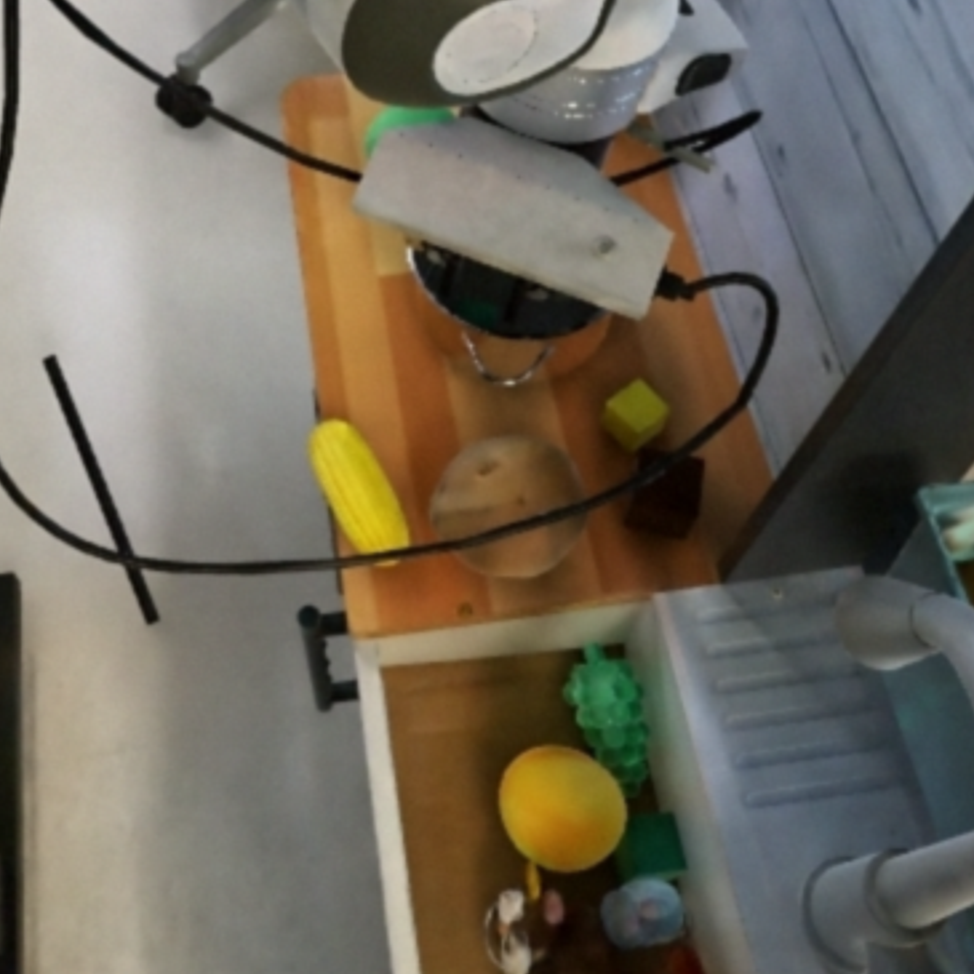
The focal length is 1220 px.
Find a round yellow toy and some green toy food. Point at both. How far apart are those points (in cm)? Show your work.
Round yellow toy: pixel (572, 820), depth ≈ 62.8 cm
Green toy food: pixel (625, 751), depth ≈ 68.1 cm
Gap in the image plane ≈ 4.1 cm
Depth gap = 68.1 - 62.8 = 5.3 cm
Total distance = sqrt(gap in the image plane^2 + depth gap^2) = sqrt(4.1^2 + 5.3^2) = 6.7 cm
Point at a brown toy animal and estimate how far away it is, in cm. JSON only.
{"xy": [583, 964], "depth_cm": 61.2}
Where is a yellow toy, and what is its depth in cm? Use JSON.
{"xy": [372, 511], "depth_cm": 64.3}
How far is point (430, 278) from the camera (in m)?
0.757
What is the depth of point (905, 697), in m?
0.551
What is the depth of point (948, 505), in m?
0.502
